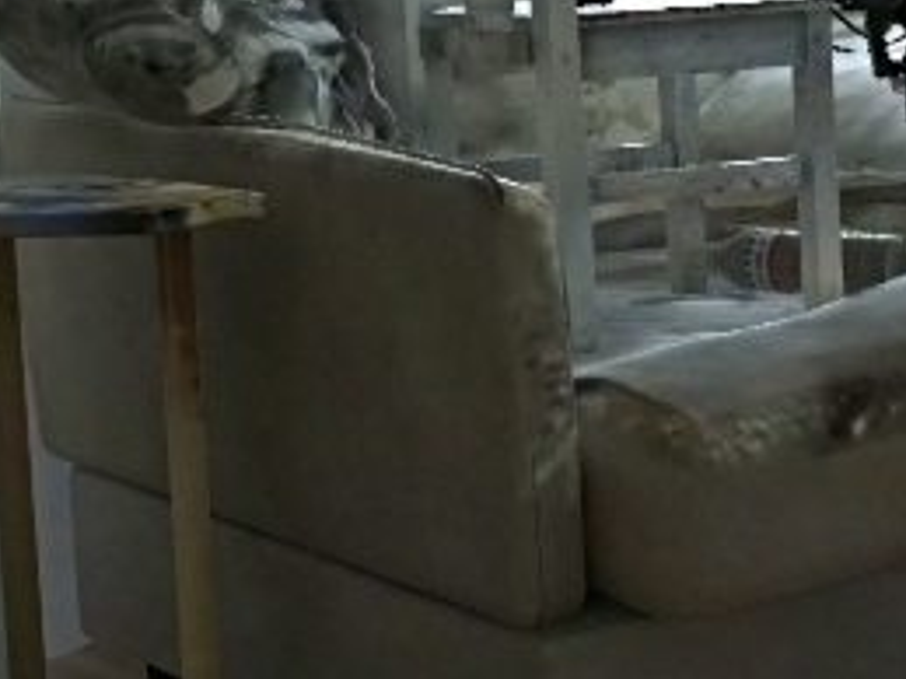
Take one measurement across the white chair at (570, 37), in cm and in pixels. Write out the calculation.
True size ≈ 38.0 cm
Edge pixels: (409, 51), (832, 15)
Size in the image = √((832 - 409)² + (51 - 15)²) = 425 px
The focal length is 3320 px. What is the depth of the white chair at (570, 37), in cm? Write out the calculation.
Depth = focal length · true size / size in the image = 3320 · 38.0 / 425 = 296.8 cm
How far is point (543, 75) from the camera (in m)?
2.800
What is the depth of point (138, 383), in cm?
306.3
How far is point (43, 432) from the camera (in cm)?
325.4
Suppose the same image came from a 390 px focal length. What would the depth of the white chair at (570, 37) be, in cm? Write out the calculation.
Depth = focal length · true size / size in the image = 390 · 38.0 / 425 = 34.9 cm
